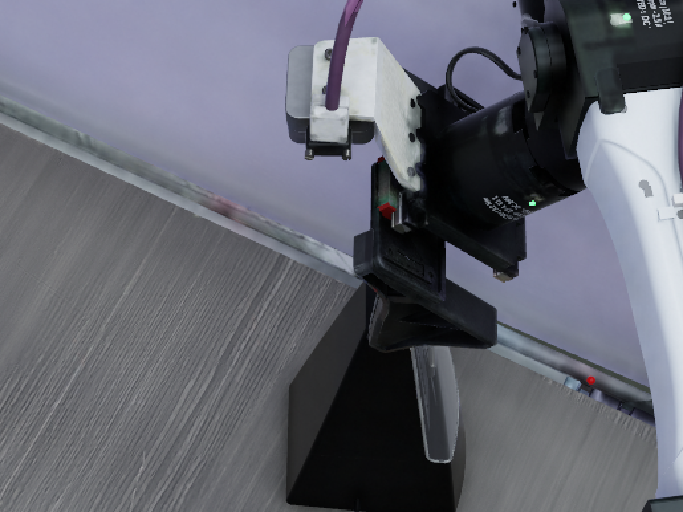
Is the surface at x=675, y=158 nearer to the point the photo was taken from than the surface at x=622, y=329? (Y/N) -> Y.
the depth at the black container at x=379, y=427, in meters? -> About 1.21 metres.
Could you estimate how far the surface at x=204, y=259 is from the camera, in meters? -> About 1.38 metres.
Camera distance of the surface at x=484, y=60, in meters? -> About 1.19 metres.
Estimate the camera's range to the surface at x=398, y=507. Report lengths in meters. -> About 1.28 metres.
What depth would a depth sensor at the camera report for the surface at x=238, y=385, in meters? -> About 1.33 metres.
Measure the straight-line distance from the surface at x=238, y=385 to the black container at x=379, y=427. Report lengths in meters. -> About 0.15 metres.
depth of the surface at x=378, y=414
Report lengths in meters. -> About 1.20 metres.
